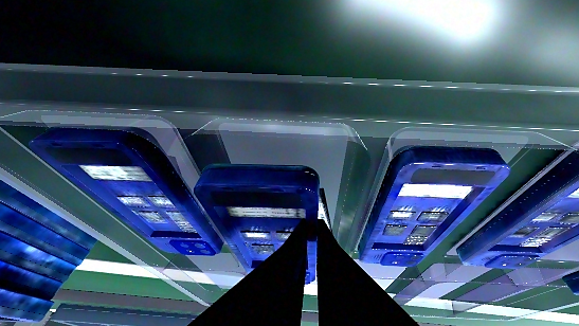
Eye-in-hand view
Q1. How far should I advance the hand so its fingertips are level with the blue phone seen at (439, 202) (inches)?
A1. 0.7 in.

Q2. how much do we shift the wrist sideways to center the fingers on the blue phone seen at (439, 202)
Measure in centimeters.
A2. Right: 7.8 cm.

